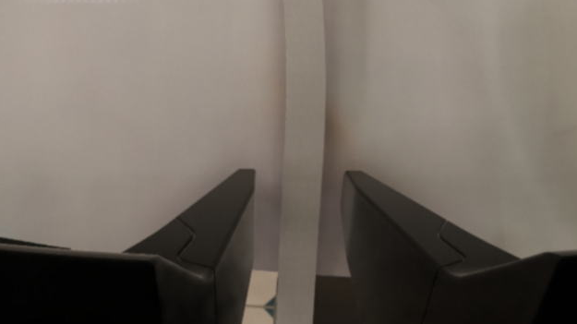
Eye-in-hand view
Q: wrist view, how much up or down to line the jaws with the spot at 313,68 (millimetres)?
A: The TCP, moving up or down in the tool frame to center on the spot at 313,68, needs to go 28 mm up.
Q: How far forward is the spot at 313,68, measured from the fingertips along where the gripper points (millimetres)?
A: The approach depth from the fingertips to the spot at 313,68 is about 9 mm.
